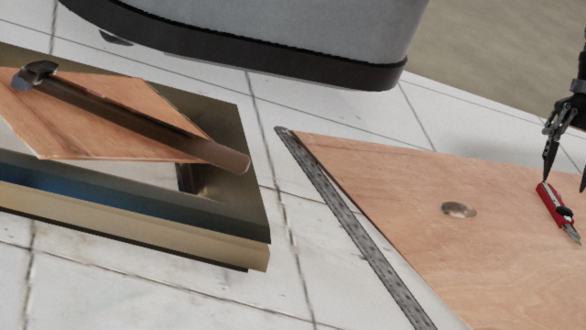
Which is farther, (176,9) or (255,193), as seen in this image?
(176,9)

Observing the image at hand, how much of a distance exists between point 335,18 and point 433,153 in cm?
26.4

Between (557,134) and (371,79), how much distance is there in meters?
0.285

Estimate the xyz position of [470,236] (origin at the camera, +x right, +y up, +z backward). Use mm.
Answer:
(234, -94, -1684)

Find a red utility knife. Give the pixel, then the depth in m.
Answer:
(548, 196), 1.904 m

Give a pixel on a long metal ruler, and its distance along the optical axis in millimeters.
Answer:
(389, 278), 1484 millimeters

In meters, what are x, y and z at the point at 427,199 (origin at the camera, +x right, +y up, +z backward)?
(0.184, -0.047, -1.744)

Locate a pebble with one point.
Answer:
(452, 207)

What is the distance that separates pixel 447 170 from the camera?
6.159 feet

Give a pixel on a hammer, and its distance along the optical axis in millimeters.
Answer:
(186, 140), 1379 millimeters

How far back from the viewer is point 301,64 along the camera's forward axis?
183.5cm

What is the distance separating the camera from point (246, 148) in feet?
4.918

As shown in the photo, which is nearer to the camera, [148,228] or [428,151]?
[148,228]

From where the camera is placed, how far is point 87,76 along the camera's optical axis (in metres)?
1.494

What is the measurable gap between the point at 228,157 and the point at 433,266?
0.326 meters

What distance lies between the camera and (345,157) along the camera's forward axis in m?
1.770

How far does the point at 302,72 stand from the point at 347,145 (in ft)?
0.414

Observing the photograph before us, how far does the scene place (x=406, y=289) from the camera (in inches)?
58.06

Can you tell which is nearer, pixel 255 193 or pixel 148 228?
pixel 148 228

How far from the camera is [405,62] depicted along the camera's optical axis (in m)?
1.978

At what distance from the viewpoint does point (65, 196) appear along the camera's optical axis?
1.283 meters
